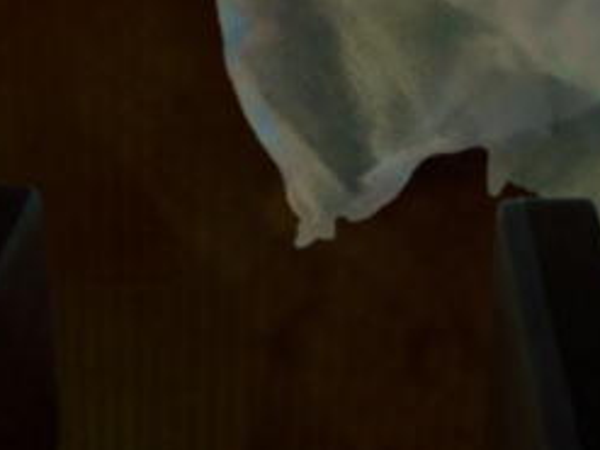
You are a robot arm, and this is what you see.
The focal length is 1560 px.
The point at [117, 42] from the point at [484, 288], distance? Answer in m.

Just about 0.066 m.

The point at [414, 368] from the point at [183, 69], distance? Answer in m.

Just about 0.059 m.

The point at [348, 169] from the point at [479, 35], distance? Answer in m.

Just about 0.026 m.

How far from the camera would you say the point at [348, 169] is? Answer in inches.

I'd say 8.6 in.

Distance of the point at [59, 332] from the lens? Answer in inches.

Its depth is about 9.0 in.

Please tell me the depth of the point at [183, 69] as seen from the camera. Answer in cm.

It's 21.3 cm away.

